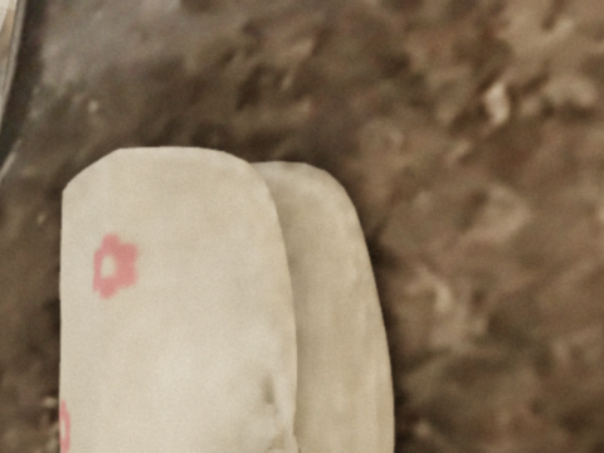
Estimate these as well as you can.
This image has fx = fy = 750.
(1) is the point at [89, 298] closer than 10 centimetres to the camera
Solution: nope
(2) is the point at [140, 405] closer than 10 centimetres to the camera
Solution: nope
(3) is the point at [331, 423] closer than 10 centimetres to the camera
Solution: nope
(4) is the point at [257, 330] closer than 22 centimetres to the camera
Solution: yep
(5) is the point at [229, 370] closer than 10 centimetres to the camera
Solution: nope
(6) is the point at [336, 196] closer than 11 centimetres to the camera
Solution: nope
